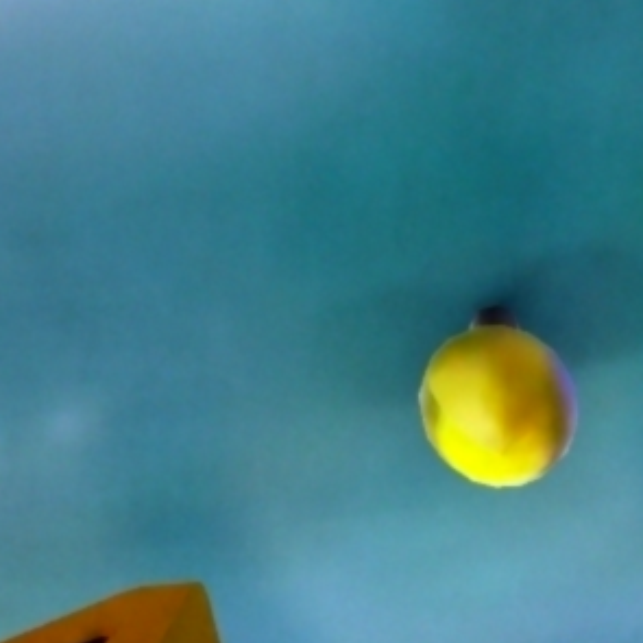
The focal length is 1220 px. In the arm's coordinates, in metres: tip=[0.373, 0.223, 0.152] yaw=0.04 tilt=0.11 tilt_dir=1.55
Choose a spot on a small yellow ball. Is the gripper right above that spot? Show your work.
Small yellow ball: pixel (524, 423)
Going straight down, the gripper lands at: (483, 179)
Error right in the picture ≈ 0.003 m
Error up in the picture ≈ -0.020 m
Picture right, in the arm's axes = (cos(yaw), sin(yaw)) = (cos(0.04), sin(0.04)) = (0.999, 0.040)
Picture up, in the arm's axes = (-sin(yaw), cos(yaw)) = (-0.040, 0.999)
Move = error right · picture right + error up · picture up = 0.003 · (0.999, 0.040) + (-0.020) · (-0.040, 0.999) = (0.004, -0.020) m
New position = tip + move = (0.373, 0.223) + (0.004, -0.020) = (0.377, 0.203) m
Length of the move = √(0.004² + (-0.020)²) = 0.02040 m
Lined up (within 0.02 m)? 0.02040 ≥ 0.02, so no
